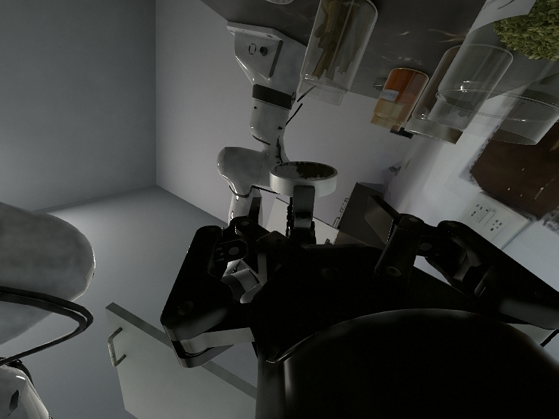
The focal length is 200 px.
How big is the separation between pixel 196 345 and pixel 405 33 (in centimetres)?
42.9

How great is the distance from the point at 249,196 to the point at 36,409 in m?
0.548

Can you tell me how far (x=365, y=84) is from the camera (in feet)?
2.129

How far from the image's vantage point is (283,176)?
0.676ft

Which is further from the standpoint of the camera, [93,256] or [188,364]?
[93,256]

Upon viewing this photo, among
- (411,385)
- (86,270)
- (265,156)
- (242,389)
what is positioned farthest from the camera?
(265,156)

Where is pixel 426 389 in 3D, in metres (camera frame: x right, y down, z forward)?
(0.022, 0.026, 0.029)

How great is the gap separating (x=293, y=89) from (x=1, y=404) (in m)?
0.667

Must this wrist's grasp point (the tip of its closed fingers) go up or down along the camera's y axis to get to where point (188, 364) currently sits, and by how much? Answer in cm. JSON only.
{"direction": "down", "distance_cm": 6.5}

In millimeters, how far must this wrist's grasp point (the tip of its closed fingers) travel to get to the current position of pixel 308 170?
64

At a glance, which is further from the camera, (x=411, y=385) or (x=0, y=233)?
(x=0, y=233)

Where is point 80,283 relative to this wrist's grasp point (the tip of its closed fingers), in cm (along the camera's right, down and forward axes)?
(-21.9, 7.9, 1.7)

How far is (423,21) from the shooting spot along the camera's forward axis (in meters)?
0.246

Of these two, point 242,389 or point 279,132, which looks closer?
point 242,389

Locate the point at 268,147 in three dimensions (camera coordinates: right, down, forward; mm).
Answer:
(-31, -183, 581)

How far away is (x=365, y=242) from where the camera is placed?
1.154 metres

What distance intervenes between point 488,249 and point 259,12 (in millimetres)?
498

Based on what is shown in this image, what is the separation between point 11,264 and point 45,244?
0.024m

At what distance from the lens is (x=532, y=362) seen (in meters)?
0.032

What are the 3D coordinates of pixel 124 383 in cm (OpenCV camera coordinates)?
(-51.1, 57.4, 64.9)

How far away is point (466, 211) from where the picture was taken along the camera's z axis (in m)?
0.603

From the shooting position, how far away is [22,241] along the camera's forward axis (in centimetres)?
15.3

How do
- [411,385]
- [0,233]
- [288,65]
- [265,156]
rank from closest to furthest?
[411,385] < [0,233] < [288,65] < [265,156]

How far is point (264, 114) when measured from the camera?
1.739ft

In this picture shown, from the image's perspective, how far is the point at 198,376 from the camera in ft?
1.493

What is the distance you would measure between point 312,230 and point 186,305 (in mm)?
156

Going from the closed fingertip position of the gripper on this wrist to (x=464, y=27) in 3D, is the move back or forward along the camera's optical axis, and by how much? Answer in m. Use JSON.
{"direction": "forward", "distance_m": 0.062}
